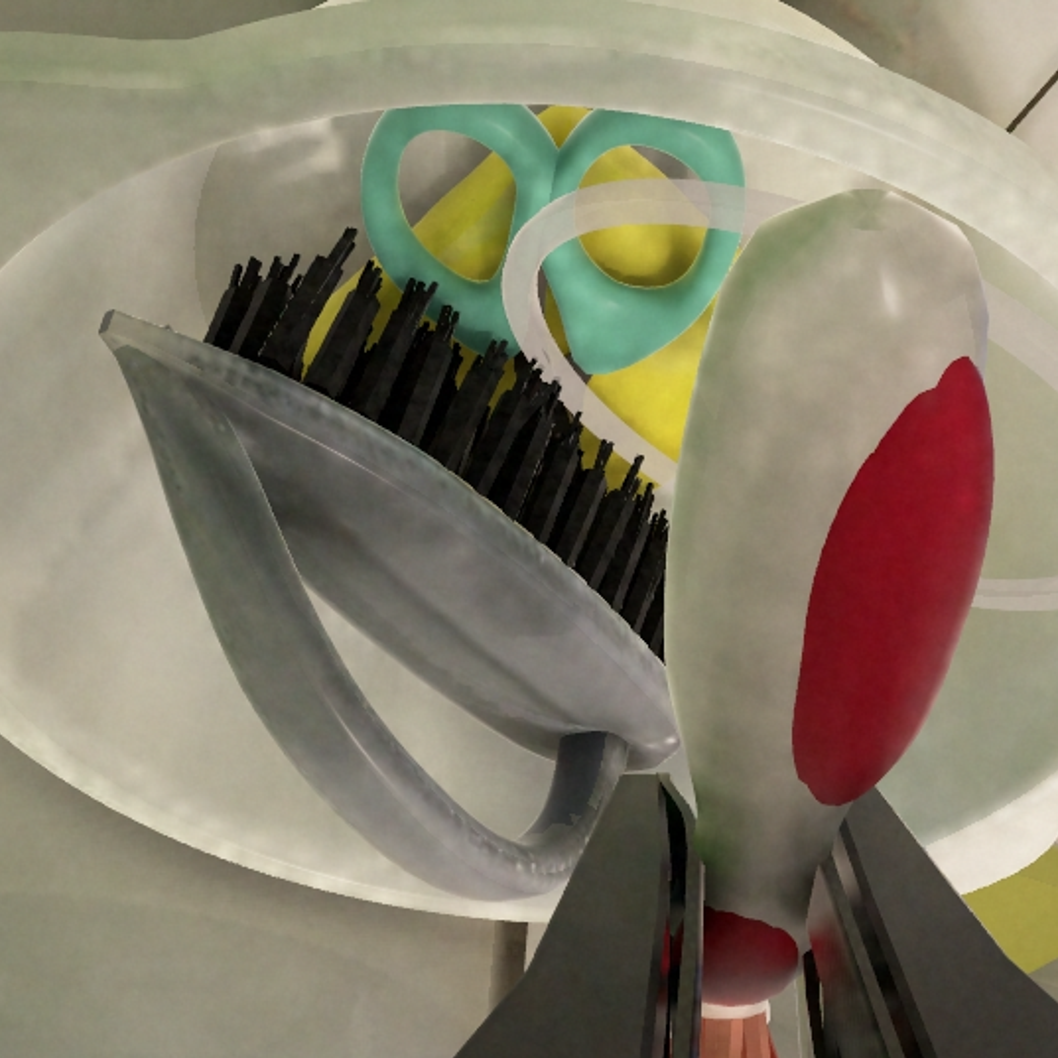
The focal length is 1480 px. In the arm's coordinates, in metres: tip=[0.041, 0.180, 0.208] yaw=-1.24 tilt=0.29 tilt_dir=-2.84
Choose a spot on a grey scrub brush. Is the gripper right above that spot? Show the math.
Grey scrub brush: at (341, 479)
Going straight down, the gripper lands at: (726, 4)
Gap right in the image ≈ -0.059 m
Gap up in the image ≈ -0.056 m
Image right, in the arm's axes = (cos(yaw), sin(yaw)) = (cos(-1.24), sin(-1.24)) = (0.325, -0.946)
Image up, in the arm's axes = (-sin(yaw), cos(yaw)) = (0.946, 0.325)
Move = gap right * image right + gap up * image up = -0.059 * (0.325, -0.946) + (-0.056) * (0.946, 0.325) = (-0.072, 0.038) m
Target = tip + move = (0.041, 0.180) + (-0.072, 0.038) = (-0.031, 0.218) m
Length of the move = sqrt((-0.072)^2 + 0.038^2) = 0.081 m
Lined up (within 0.02 m)? 0.081 >= 0.02, so no
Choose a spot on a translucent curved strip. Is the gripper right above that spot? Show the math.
Translucent curved strip: at (1057, 353)
Going straight down, the gripper lands at: (726, 4)
Gap right in the image ≈ 0.041 m
Gap up in the image ≈ -0.014 m
Image right, in the arm's axes = (cos(yaw), sin(yaw)) = (cos(-1.24), sin(-1.24)) = (0.325, -0.946)
Image up, in the arm's axes = (-sin(yaw), cos(yaw)) = (0.946, 0.325)
Move = gap right * image right + gap up * image up = 0.041 * (0.325, -0.946) + (-0.014) * (0.946, 0.325) = (0.000, -0.043) m
Target = tip + move = (0.041, 0.180) + (0.000, -0.043) = (0.041, 0.137) m
Length of the move = sqrt(0.000^2 + (-0.043)^2) = 0.043 m
Lined up (within 0.02 m)? 0.043 >= 0.02, so no
